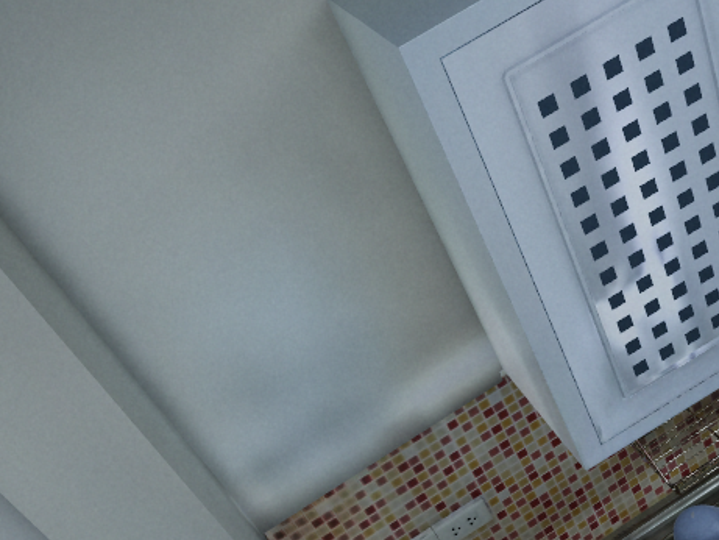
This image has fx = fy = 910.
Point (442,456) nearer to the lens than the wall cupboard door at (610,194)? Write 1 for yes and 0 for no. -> 0
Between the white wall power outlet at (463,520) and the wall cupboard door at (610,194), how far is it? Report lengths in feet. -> 3.0 ft
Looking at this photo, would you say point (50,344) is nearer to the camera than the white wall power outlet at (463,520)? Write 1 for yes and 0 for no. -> 1
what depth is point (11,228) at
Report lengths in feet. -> 4.4 ft
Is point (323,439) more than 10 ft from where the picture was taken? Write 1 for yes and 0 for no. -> 0
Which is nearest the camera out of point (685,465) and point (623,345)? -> point (623,345)
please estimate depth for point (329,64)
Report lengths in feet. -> 4.6 ft
